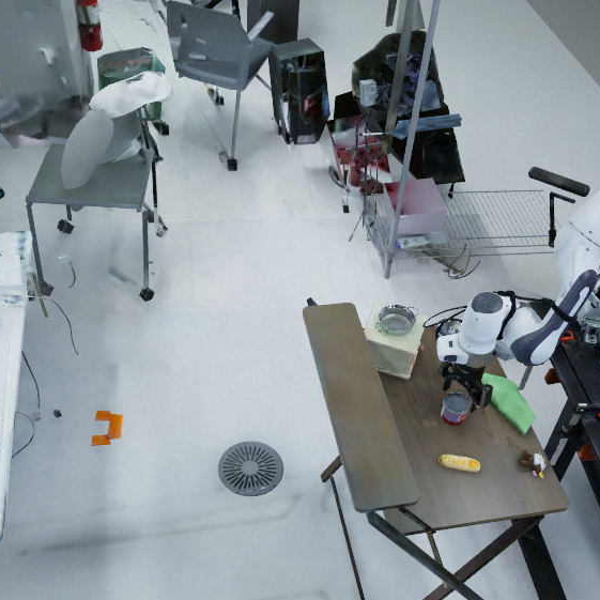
Input: Say how far the yellow bread roll at (444, 460) is from the green cloth at (510, 406).
A) 99 cm
B) 52 cm
C) 192 cm
D) 27 cm
Output: D) 27 cm
Input: For this image, determine the depth of the metal pot at (397, 329).
A) 339 cm
B) 205 cm
Output: B) 205 cm
Input: Give the depth of point (380, 350) relative to the camera.
A) 204 cm
B) 97 cm
Output: A) 204 cm
Input: Tell me the distance between the camera and the green cloth at (510, 406).
A) 200 cm
B) 123 cm
Output: A) 200 cm
Input: Guess how far point (144, 389) is from the lens.
A) 550 cm
B) 1042 cm
C) 290 cm
Output: C) 290 cm
